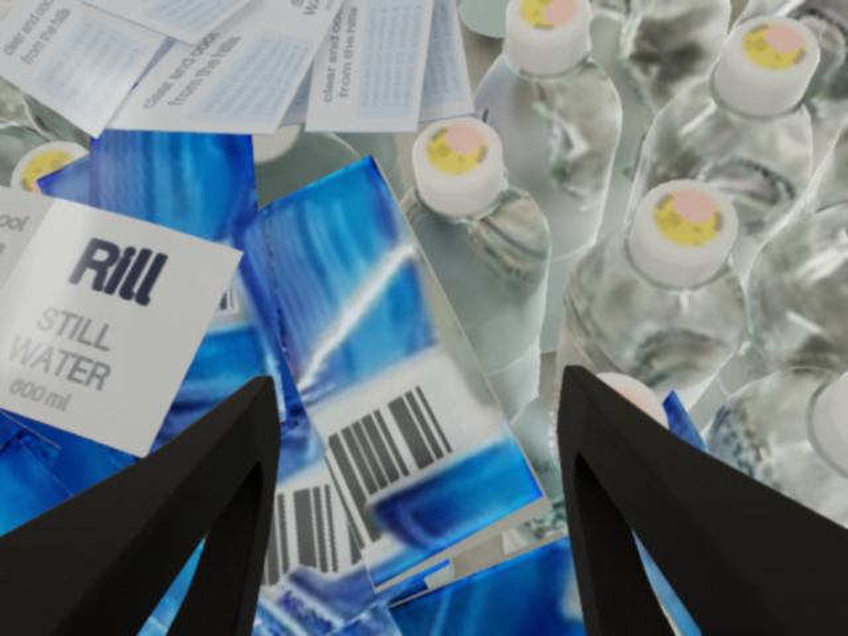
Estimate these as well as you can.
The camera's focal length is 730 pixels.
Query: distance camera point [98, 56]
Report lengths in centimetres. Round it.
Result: 23
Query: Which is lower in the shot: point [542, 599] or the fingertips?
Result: point [542, 599]
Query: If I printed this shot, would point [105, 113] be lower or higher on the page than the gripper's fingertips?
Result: higher
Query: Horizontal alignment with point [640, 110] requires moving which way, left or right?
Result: right
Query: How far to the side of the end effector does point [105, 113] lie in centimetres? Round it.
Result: 10 to the left
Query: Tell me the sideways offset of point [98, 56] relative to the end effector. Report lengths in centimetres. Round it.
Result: 10 to the left
